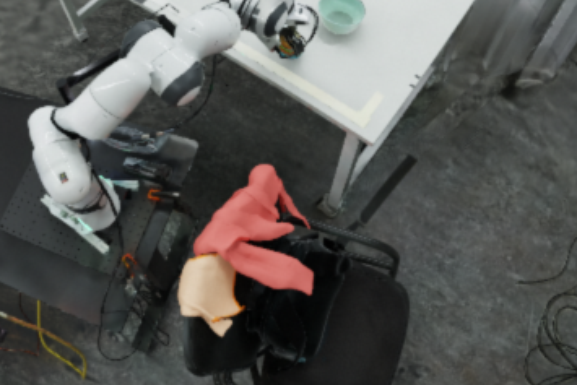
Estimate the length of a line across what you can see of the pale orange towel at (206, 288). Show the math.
Actual size ≈ 17.5 cm
Endpoints: (182, 269), (237, 313)
Size in the image = √((237 - 182)² + (313 - 269)²) = 70 px
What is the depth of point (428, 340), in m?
1.950
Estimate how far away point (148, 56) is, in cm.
109.8
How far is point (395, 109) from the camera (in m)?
1.562
